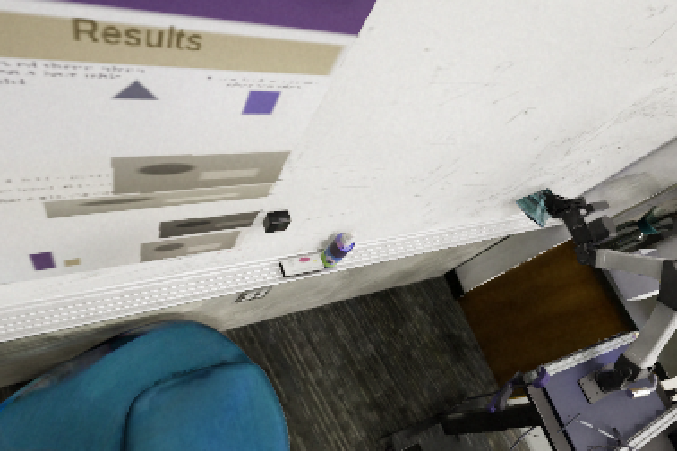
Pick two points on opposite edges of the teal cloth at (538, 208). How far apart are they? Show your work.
Actual size ~ 11.9 cm
Edges: (532, 193), (545, 225)
Size in pixels = sqrt((545 - 532)**2 + (225 - 193)**2) = 35 px
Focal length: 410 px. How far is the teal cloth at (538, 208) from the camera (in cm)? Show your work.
Distance = focal length * actual size / size in pixels = 410 * 11.9 / 35 = 139.4 cm
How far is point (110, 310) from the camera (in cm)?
92.9
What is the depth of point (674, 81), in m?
0.972
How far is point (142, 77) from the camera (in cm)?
45.1
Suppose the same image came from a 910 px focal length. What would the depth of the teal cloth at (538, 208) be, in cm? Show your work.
Distance = focal length * actual size / size in pixels = 910 * 11.9 / 35 = 309.4 cm
